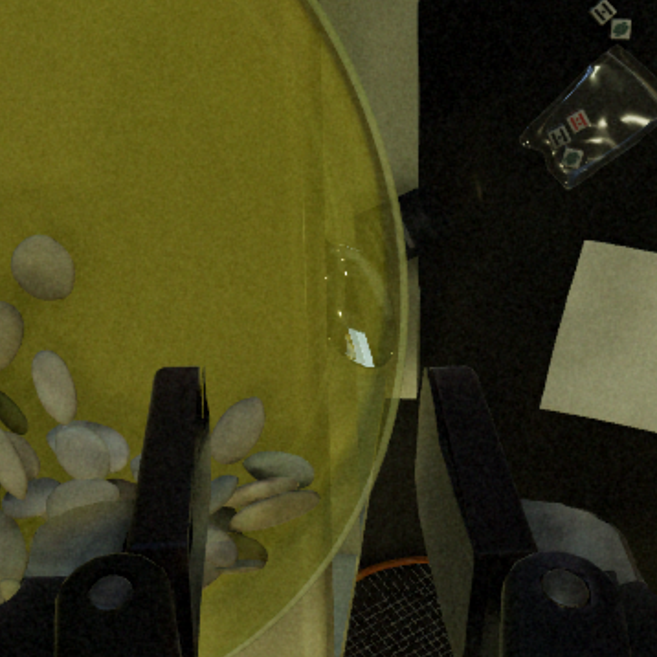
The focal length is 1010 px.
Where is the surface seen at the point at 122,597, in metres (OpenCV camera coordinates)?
(-0.021, 0.027, 0.100)

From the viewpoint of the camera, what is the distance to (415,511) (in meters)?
1.022

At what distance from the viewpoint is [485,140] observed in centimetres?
90.8

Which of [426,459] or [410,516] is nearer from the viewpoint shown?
[426,459]

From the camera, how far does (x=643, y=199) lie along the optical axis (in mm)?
909

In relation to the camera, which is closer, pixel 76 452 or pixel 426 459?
pixel 426 459

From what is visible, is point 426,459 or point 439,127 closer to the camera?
point 426,459

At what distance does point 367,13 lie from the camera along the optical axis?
803mm

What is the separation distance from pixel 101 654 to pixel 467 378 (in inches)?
2.53

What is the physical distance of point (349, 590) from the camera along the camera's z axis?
1.814 feet

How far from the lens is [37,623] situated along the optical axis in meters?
0.105

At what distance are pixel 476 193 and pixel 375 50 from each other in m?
0.179

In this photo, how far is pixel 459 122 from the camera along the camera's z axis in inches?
35.64

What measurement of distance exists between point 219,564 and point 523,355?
79.1cm

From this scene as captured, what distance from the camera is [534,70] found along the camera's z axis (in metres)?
0.886

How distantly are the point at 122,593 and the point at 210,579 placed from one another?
0.337ft

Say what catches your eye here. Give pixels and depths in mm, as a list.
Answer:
- pumpkin seed (54, 375): 200 mm

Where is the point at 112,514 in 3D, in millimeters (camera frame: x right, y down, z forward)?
(-26, 22, 118)
